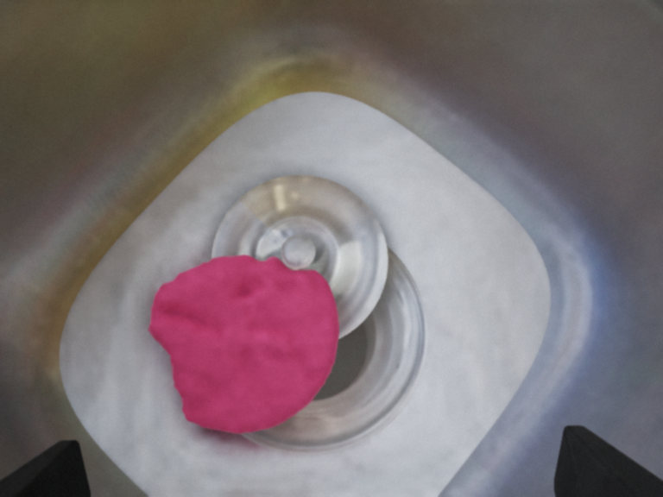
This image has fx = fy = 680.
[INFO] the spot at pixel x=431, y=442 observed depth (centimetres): 31.6
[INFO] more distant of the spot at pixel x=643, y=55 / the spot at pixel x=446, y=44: spot at pixel x=446, y=44
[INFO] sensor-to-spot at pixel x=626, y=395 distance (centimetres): 26.2
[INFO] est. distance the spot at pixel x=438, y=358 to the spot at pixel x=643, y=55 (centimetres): 16.2
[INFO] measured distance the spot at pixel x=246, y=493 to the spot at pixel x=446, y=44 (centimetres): 22.4
